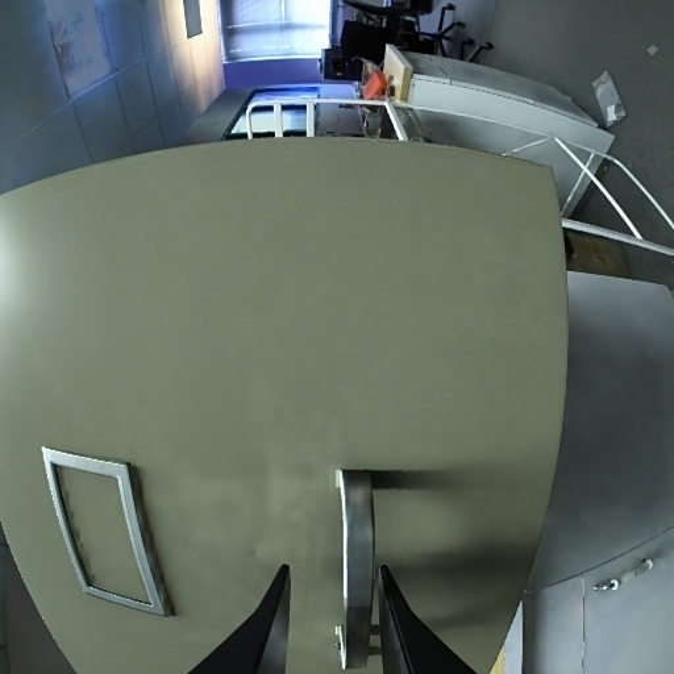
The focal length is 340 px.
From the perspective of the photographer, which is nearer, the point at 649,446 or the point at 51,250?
the point at 51,250

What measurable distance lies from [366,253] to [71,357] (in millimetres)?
129

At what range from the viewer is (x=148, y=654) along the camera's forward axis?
0.381 ft

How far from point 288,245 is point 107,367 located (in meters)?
0.087

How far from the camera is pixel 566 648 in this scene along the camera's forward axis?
0.271 m

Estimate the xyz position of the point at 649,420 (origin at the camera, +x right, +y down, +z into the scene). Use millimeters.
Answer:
(627, 168, 468)

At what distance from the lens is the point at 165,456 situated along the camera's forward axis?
116 mm

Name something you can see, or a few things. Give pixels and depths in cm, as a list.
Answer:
- clear bag (607, 100): 83.8 cm

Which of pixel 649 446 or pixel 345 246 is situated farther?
pixel 649 446

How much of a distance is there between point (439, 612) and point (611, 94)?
5.496 ft

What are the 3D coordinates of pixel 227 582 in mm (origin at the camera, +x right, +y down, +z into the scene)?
(-48, 108, 118)

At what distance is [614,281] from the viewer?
0.663m

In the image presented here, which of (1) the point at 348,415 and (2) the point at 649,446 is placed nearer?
(1) the point at 348,415

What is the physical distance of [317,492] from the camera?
0.391 ft

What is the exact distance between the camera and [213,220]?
0.116 metres

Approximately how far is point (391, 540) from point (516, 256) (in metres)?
0.125

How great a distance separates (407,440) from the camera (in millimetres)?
120

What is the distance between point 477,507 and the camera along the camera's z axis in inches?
4.80
